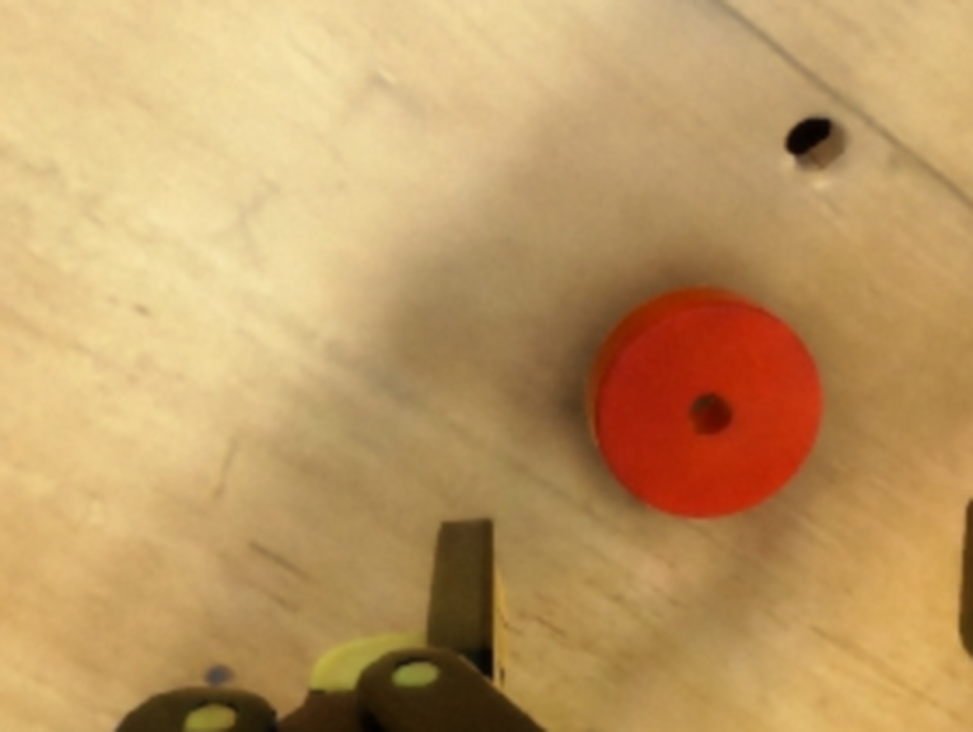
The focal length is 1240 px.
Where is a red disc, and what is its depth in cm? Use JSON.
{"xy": [621, 408], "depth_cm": 19.3}
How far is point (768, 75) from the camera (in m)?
0.190
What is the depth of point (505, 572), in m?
0.210
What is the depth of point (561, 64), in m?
0.188
